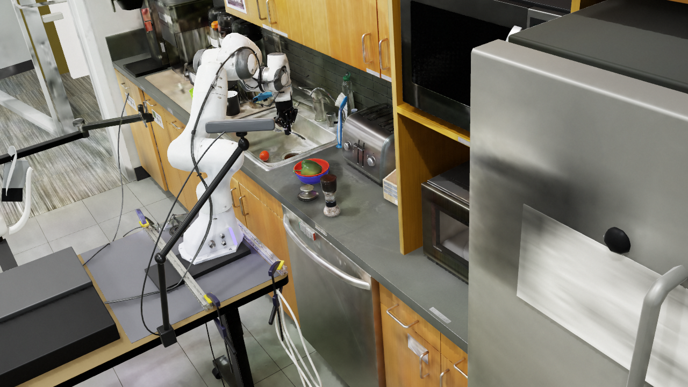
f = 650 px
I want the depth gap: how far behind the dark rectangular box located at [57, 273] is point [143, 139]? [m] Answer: 2.06 metres.
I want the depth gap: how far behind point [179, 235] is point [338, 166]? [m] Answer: 0.97 metres.
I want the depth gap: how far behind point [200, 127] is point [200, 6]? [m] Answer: 1.46 metres.
